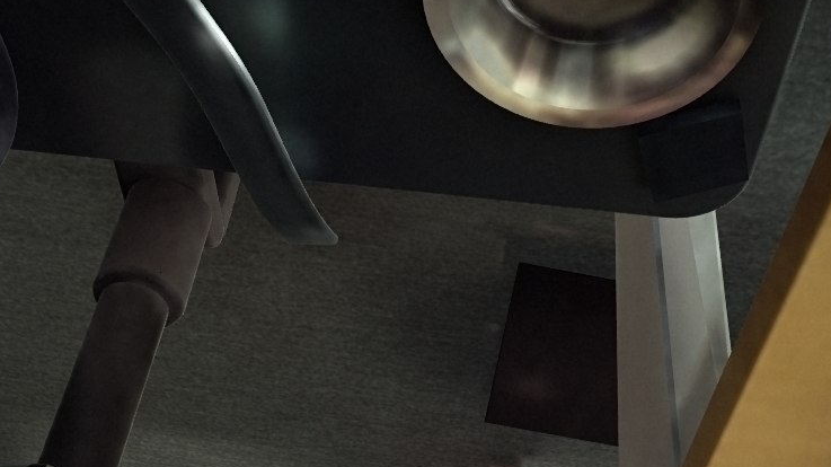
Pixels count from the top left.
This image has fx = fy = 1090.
Horizontally, the point at x=530, y=132 is offset from the gripper to the right.
Along where the gripper points, the separation between its tips and the point at x=530, y=132 is 13.8 centimeters.
